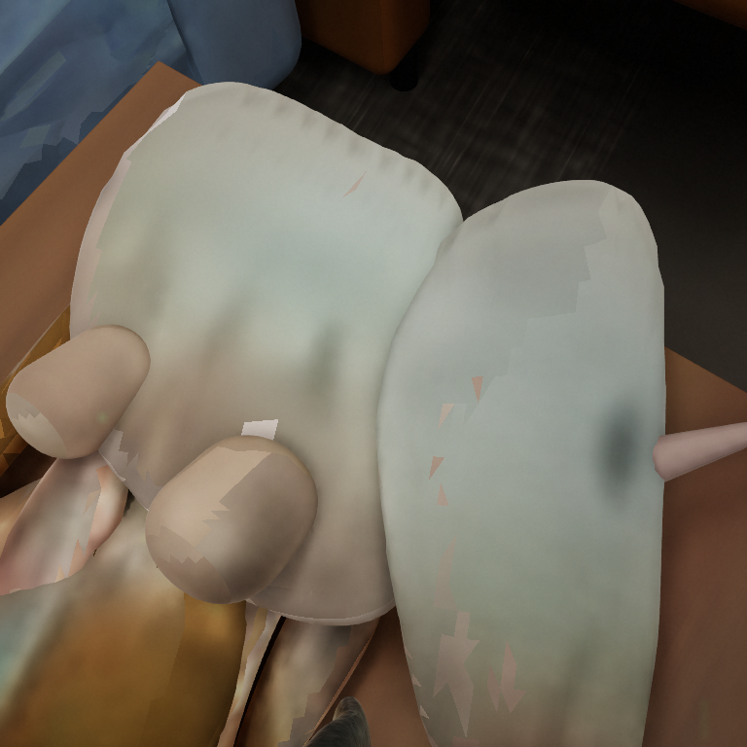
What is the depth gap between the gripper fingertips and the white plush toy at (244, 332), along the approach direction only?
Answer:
4.4 centimeters.
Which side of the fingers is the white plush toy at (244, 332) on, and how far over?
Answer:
Left: 8.5 centimeters.
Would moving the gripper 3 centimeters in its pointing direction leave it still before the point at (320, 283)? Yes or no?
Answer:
Yes.
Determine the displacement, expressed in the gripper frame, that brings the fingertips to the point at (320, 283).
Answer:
Left: 6.2 centimeters, up: 11.6 centimeters and forward: 4.9 centimeters.
